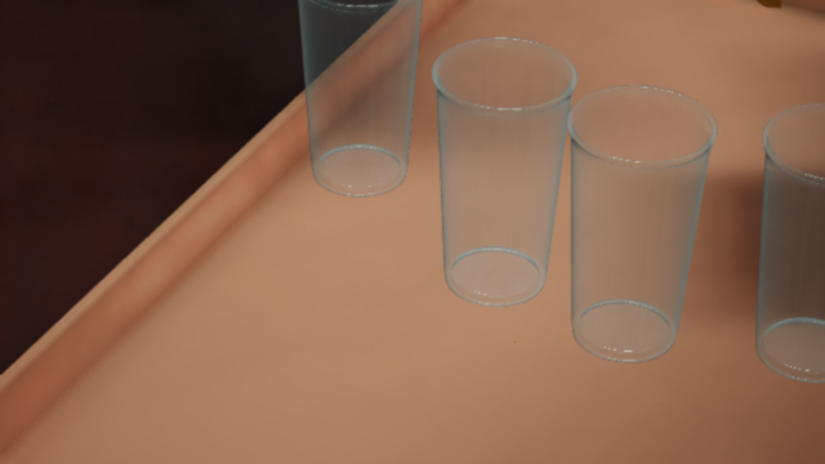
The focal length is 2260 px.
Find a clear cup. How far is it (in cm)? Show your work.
Position in the image: (658, 208)
Opposite edges: (641, 85), (641, 362)
Size in pixels = 362 - 85 = 277 px
Actual size ~ 6.1 cm
Distance from the camera = focal length * actual size / size in pixels = 2260 * 6.1 / 277 = 49.8 cm
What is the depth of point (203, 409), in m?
0.48
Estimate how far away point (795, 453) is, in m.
0.47
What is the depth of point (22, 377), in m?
0.47
